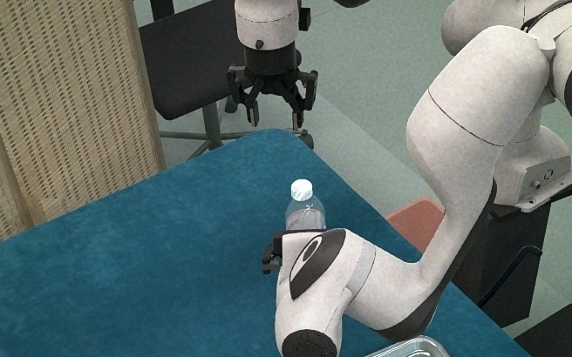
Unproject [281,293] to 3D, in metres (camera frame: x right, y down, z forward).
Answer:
(-0.007, 0.155, 1.187)

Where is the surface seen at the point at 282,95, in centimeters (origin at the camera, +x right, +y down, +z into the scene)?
(-0.5, -12.5, 131.2)

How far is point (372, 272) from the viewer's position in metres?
1.089

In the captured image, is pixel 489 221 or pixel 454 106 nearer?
pixel 454 106

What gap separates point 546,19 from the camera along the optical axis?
3.313ft

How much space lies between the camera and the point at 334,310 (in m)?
1.079

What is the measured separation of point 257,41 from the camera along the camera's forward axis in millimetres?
1222

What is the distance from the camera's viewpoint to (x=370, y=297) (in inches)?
42.84

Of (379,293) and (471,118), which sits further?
(379,293)

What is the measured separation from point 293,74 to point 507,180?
509 mm

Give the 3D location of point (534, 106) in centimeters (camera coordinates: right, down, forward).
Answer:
(27.9, -8.1, 99.3)

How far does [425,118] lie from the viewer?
99.2cm

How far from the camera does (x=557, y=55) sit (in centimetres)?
95.7

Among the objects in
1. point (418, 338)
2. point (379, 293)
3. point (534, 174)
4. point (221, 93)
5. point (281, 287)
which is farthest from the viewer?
point (221, 93)

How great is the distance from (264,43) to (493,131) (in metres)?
0.388

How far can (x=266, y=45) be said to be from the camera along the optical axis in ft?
4.024

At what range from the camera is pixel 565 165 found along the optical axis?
163.7 centimetres

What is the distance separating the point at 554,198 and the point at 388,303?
0.660 metres

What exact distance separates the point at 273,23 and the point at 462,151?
14.17 inches

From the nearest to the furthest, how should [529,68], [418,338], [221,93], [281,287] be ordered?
[529,68] → [281,287] → [418,338] → [221,93]

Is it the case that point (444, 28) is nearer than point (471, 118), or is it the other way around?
point (471, 118)

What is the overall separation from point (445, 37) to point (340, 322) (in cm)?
56.0

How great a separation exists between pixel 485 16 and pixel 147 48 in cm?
141.1
